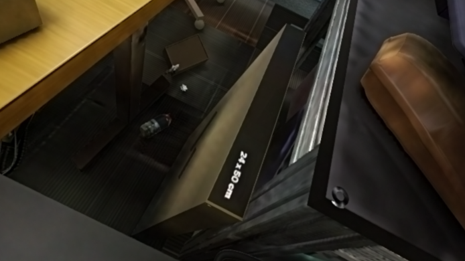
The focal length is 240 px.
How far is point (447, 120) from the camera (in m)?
0.138
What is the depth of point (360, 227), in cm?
14.1
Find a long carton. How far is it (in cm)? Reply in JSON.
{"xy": [228, 171], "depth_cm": 29.9}
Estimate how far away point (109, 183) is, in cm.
88.0
